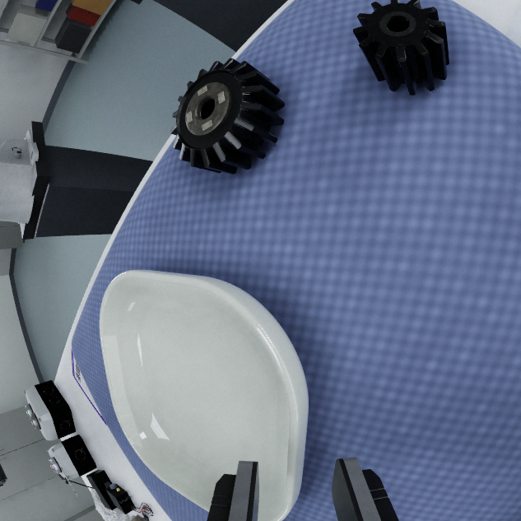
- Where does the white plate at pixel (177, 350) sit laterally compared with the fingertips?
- 6.4 cm to the left
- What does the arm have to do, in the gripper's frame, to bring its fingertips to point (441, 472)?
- 6.4 cm to the right, 1.0 cm down, 0.6 cm forward
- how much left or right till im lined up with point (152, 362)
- 8.7 cm to the left
